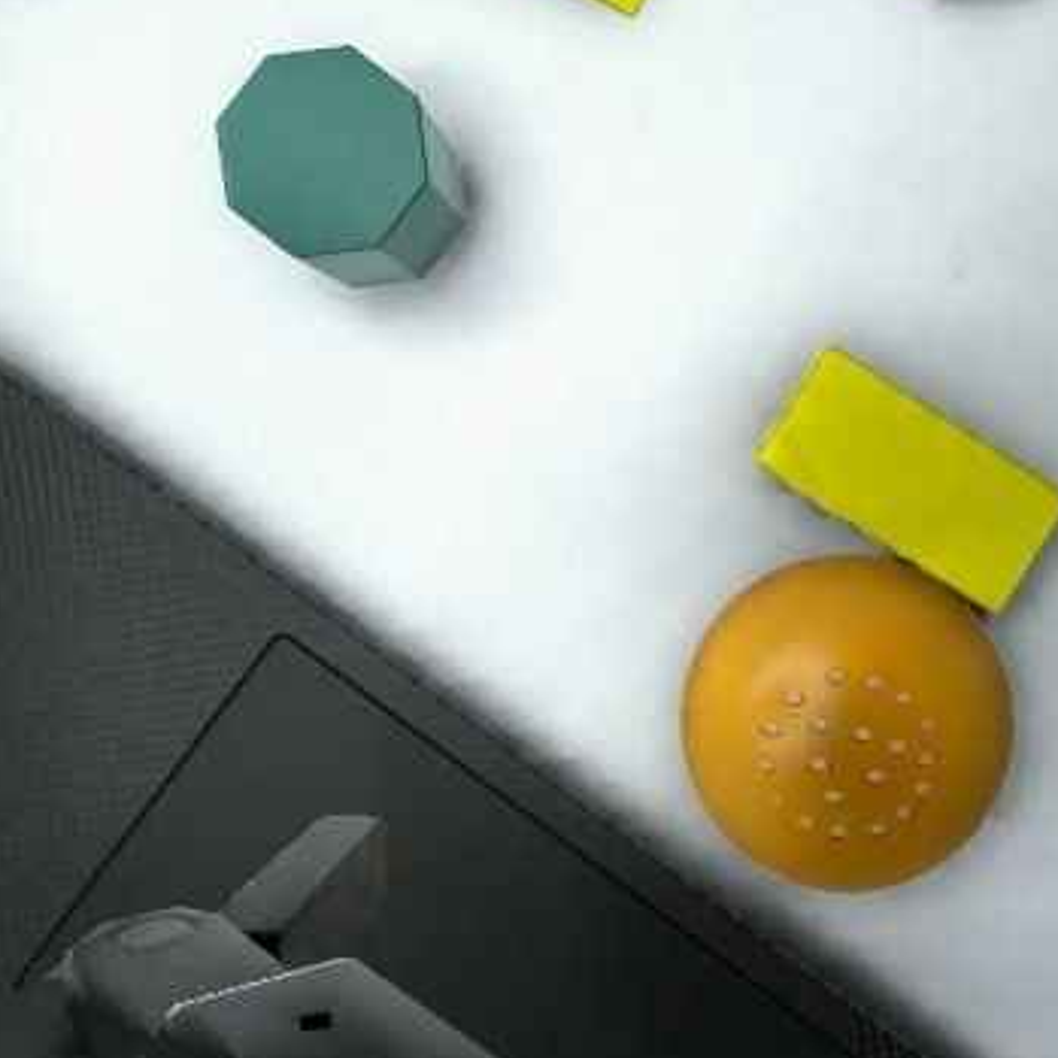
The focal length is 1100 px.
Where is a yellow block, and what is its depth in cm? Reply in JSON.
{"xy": [904, 489], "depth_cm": 22.6}
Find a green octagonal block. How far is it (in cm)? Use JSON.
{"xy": [359, 216], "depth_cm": 20.0}
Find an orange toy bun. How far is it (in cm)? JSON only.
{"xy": [871, 683], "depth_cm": 22.1}
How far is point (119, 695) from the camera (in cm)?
22.4
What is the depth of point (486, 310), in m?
0.240
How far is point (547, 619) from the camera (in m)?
0.240
